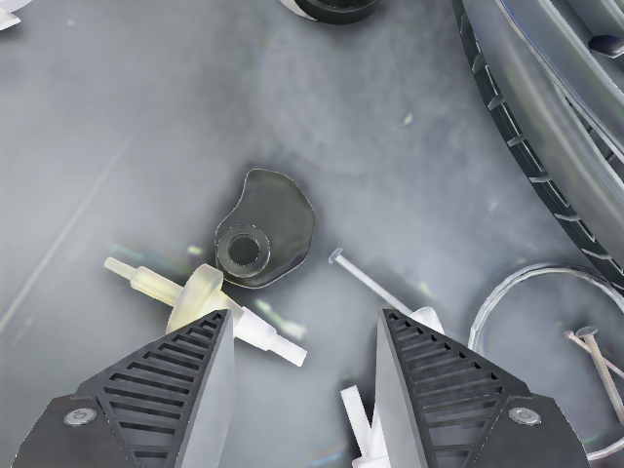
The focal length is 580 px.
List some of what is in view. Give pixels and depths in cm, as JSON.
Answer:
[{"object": "yellow disc", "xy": [192, 298], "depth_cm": 18.6}, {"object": "thin white rod", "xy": [350, 267], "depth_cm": 21.4}, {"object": "small black cap", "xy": [257, 221], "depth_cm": 21.0}]

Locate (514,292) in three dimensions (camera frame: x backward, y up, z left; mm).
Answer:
(-222, -22, -78)

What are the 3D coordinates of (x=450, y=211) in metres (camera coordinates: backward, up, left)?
(-0.226, 0.009, -0.054)

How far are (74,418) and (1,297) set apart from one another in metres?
0.12

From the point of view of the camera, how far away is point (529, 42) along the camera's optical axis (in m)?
0.12

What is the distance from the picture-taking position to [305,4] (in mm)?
229

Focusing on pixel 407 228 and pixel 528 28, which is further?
pixel 407 228

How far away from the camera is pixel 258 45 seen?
231mm

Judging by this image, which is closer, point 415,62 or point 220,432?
point 220,432

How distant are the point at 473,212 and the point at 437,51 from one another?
0.07 meters

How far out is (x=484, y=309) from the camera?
0.698 feet

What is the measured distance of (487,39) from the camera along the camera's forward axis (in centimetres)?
17.4

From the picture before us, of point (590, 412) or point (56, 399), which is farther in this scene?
point (590, 412)

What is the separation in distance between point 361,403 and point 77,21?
0.18 metres

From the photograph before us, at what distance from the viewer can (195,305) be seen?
7.32 inches

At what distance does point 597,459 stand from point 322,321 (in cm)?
11.4

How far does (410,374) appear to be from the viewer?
12.1 centimetres

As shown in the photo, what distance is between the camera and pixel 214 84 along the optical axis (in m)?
0.23
